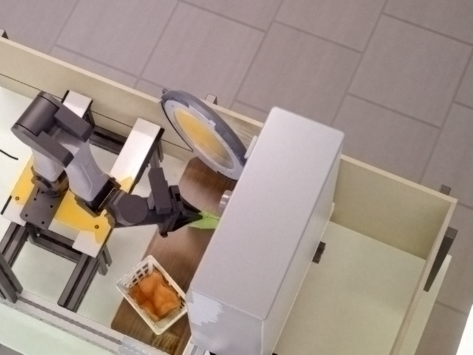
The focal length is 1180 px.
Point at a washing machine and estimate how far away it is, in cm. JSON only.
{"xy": [263, 225], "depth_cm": 205.2}
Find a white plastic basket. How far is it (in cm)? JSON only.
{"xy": [119, 285], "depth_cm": 246.8}
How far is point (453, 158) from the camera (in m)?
3.499
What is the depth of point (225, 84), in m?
3.665
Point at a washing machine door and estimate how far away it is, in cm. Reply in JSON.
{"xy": [215, 151], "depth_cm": 242.4}
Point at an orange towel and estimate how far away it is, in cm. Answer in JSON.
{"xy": [164, 296], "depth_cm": 247.1}
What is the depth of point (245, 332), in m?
2.119
